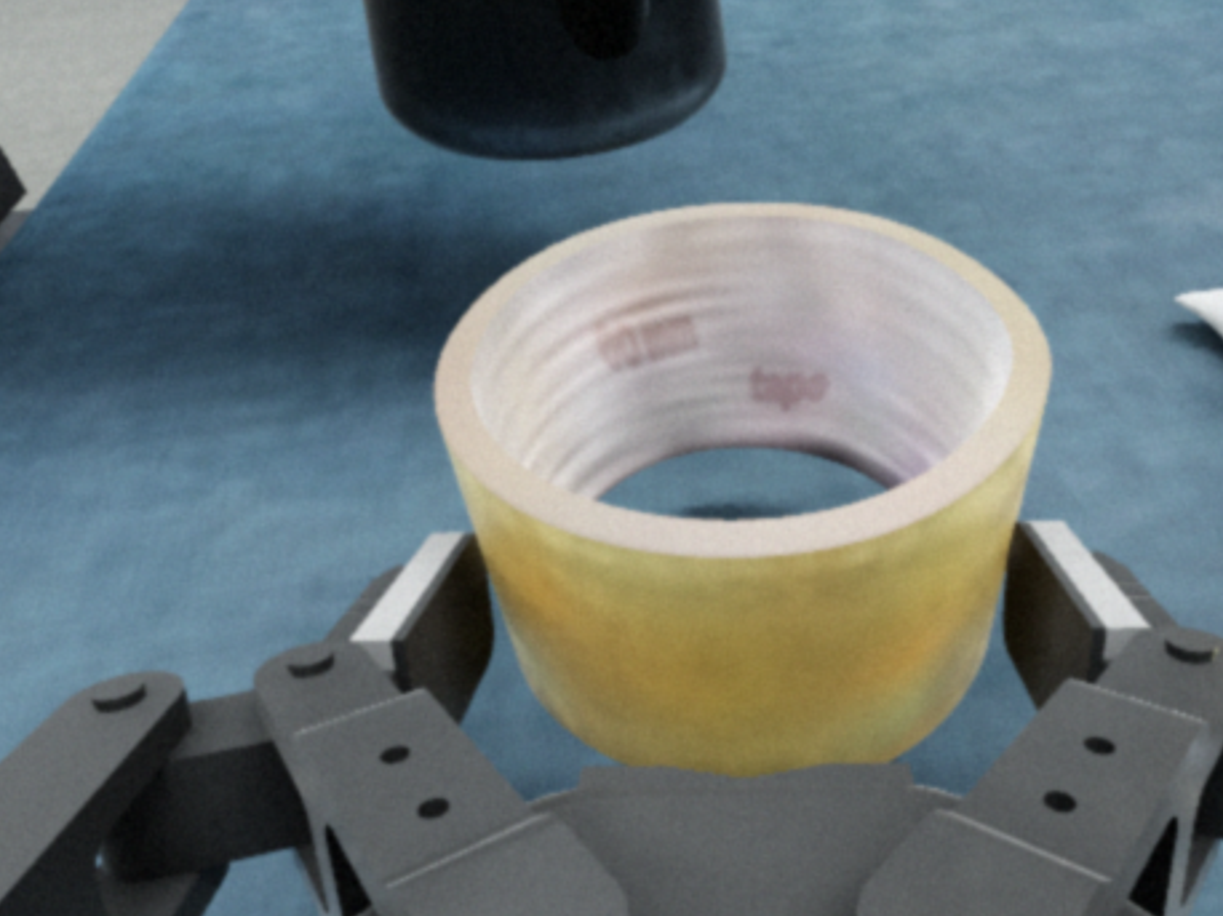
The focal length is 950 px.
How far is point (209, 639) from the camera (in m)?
0.205
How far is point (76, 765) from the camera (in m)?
0.090
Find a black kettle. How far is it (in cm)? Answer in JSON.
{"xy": [519, 60], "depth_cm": 20.8}
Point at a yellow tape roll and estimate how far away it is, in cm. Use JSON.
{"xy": [730, 311], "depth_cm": 18.3}
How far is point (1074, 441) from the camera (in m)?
0.239
